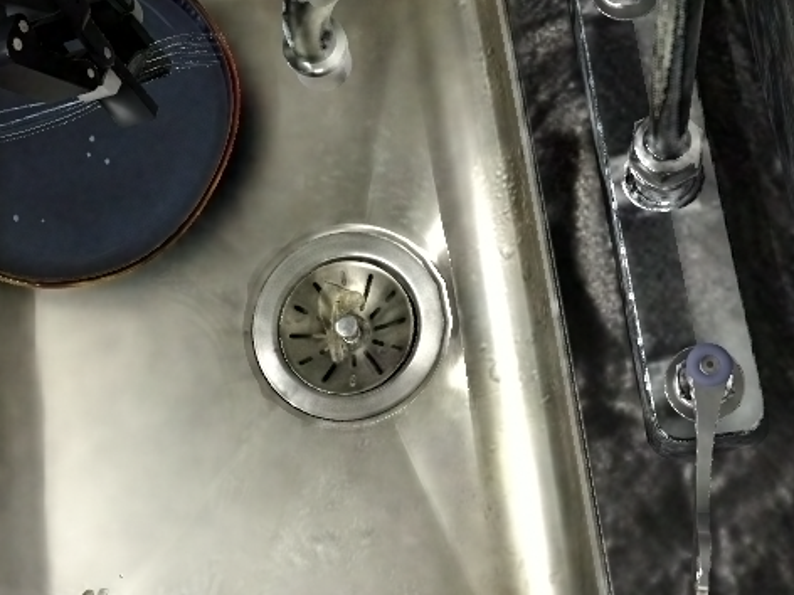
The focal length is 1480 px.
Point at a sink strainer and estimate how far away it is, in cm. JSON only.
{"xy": [364, 348], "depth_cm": 90.1}
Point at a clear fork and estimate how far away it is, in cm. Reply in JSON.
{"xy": [7, 128], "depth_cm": 75.5}
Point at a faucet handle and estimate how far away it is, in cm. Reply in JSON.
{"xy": [717, 363], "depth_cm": 62.8}
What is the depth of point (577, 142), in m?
0.738
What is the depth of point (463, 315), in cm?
87.2
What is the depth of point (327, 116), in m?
0.926
